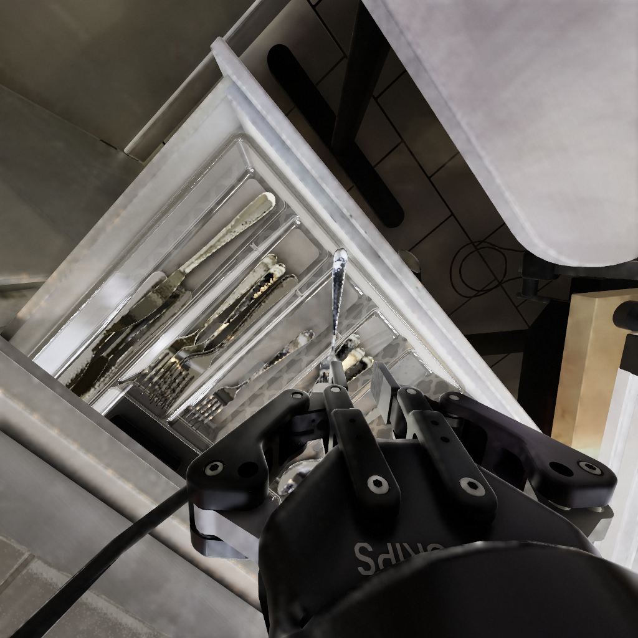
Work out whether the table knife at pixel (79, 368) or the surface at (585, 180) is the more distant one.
table knife at pixel (79, 368)
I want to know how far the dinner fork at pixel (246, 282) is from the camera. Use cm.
27.4
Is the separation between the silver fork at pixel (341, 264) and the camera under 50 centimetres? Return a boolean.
true
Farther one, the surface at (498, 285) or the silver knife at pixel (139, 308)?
surface at (498, 285)
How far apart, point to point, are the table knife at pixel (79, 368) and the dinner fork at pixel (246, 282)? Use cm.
21.1
